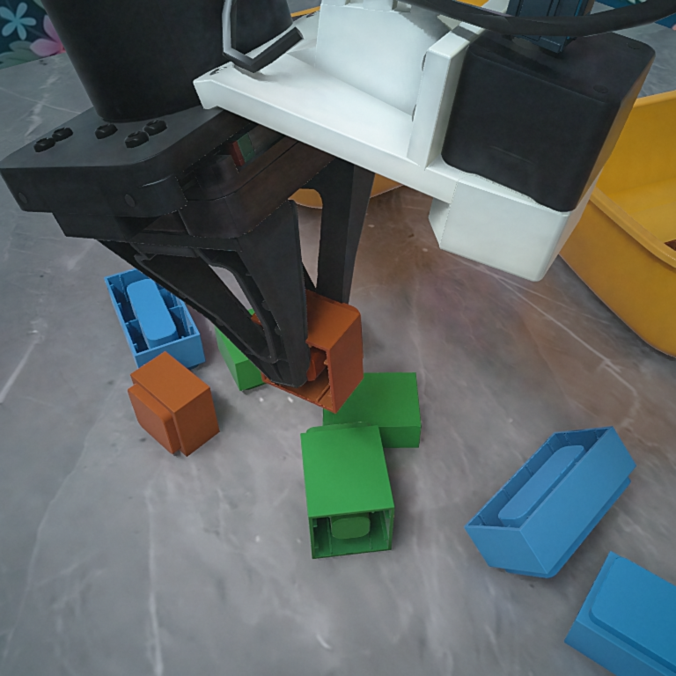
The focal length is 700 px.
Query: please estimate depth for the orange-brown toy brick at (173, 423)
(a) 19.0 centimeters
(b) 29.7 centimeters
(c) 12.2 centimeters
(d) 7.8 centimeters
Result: b
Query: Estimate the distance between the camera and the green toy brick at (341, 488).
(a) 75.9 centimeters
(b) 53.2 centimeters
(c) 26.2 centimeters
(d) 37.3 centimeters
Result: c
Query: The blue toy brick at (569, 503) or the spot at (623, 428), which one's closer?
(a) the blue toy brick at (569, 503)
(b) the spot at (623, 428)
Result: a
